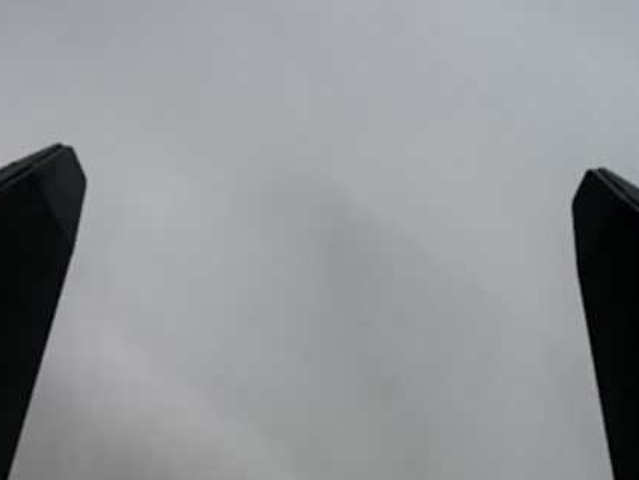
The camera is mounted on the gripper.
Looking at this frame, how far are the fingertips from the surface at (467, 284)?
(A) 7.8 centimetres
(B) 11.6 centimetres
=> A
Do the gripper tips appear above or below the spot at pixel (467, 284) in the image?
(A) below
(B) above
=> B
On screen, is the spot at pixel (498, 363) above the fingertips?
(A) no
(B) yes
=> A
